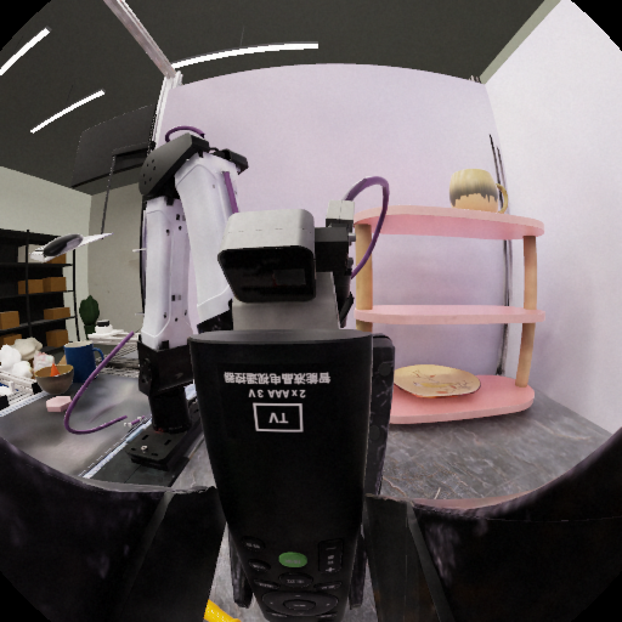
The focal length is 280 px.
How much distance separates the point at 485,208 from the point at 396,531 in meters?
0.514

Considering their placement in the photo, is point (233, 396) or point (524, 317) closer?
point (233, 396)

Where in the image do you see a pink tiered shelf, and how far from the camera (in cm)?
[496,225], 39.3 cm

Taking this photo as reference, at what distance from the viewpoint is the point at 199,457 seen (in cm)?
34.6

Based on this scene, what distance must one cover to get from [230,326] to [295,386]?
197 mm

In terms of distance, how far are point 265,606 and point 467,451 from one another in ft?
1.224

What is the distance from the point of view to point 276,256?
114 millimetres

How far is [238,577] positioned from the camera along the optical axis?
72mm

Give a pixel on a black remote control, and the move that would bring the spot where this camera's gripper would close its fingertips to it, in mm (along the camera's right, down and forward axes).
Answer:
[301,530], offset (3, 5, -12)

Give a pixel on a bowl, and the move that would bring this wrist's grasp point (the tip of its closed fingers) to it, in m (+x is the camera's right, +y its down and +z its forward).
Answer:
(63,380), offset (-0.573, 0.110, 0.387)

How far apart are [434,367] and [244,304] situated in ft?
1.940

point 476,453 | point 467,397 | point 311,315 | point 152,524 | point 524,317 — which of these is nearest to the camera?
point 152,524

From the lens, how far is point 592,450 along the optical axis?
234 millimetres

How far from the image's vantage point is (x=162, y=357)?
320 millimetres

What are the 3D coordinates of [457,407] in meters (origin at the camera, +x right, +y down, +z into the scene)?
(0.256, 0.169, 0.423)

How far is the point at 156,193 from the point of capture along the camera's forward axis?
29.1 centimetres

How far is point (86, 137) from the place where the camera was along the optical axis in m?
0.663

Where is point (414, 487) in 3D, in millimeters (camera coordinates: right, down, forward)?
(127, 216, 278)

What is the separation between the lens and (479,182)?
1.293 feet

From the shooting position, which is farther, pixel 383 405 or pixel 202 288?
pixel 202 288

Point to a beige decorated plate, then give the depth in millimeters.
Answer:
[444,379], 546 millimeters
